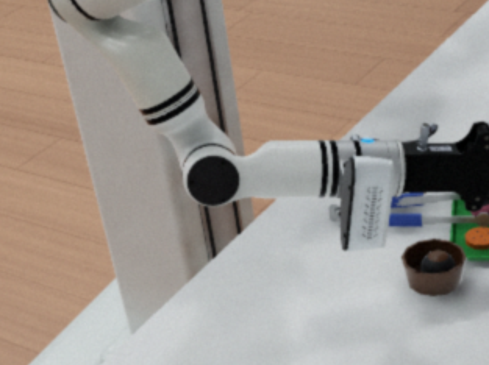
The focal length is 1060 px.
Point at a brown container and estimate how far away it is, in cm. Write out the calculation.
Pixel: (441, 281)
Endpoints: (404, 267), (463, 267)
Size in the image = 463 - 404 = 59 px
Actual size: about 6.1 cm
Depth = focal length * actual size / size in the image = 1060 * 6.1 / 59 = 109.6 cm
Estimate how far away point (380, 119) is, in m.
1.465
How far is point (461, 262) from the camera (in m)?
1.113
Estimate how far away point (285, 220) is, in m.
1.286
